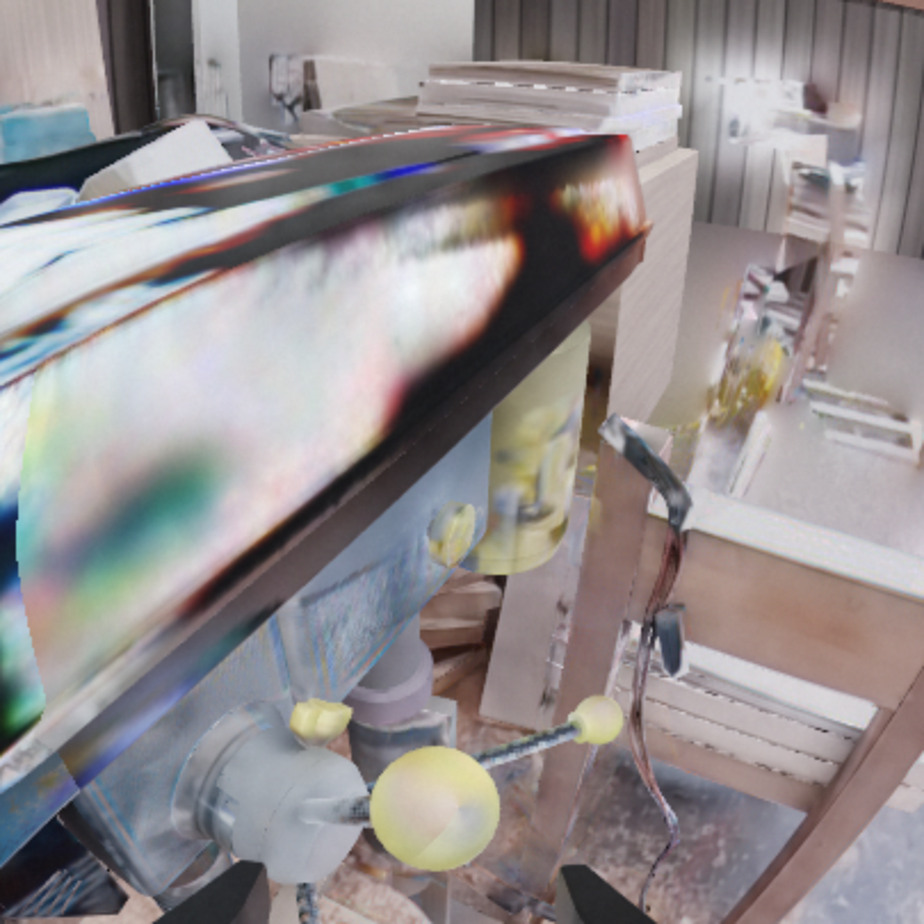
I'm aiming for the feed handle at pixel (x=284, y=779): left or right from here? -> Left
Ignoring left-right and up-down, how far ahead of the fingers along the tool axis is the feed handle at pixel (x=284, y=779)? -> About 5.6 in
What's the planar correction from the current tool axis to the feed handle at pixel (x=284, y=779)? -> 2.0 in left; 2.6 in down
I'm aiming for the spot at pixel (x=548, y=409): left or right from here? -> Right
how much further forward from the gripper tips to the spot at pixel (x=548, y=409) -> About 13.4 in
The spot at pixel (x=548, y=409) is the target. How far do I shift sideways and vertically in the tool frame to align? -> 2.9 in right; 2.4 in up
